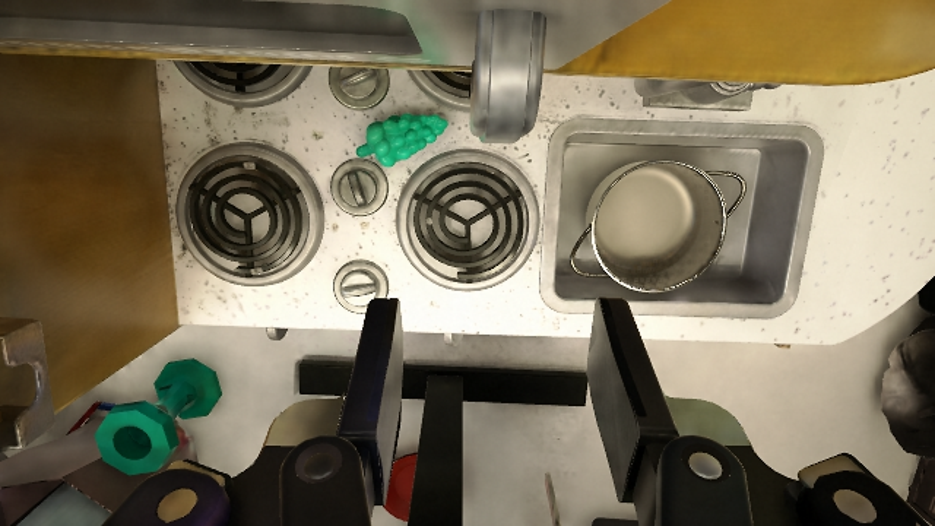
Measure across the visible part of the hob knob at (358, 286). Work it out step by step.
Actual span ≈ 3.5 cm
Edges: (358, 270), (358, 306)
Span in pixels = 306 - 270 = 36 px
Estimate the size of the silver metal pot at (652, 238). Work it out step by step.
Actual span ≈ 13.2 cm
Edges: (588, 205), (723, 241)
Span in pixels = sqrt((723 - 588)^2 + (241 - 205)^2) = 140 px
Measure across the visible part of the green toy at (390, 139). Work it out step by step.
Actual span ≈ 7.8 cm
Edges: (357, 155), (439, 118)
Span in pixels = sqrt((439 - 357)^2 + (155 - 118)^2) = 90 px
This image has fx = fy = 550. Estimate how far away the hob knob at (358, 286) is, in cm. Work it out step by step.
Depth = focal length * actual span / span in pixels = 550 * 3.5 / 36 = 53.5 cm
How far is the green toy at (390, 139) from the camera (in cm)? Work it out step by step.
Depth = focal length * actual span / span in pixels = 550 * 7.8 / 90 = 47.7 cm
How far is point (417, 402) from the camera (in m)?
1.190
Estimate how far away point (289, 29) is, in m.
0.220
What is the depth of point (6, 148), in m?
0.332
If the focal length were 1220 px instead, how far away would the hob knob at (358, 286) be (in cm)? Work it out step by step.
Depth = focal length * actual span / span in pixels = 1220 * 3.5 / 36 = 118.6 cm
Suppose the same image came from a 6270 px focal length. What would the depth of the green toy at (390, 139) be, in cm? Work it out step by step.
Depth = focal length * actual span / span in pixels = 6270 * 7.8 / 90 = 543.4 cm
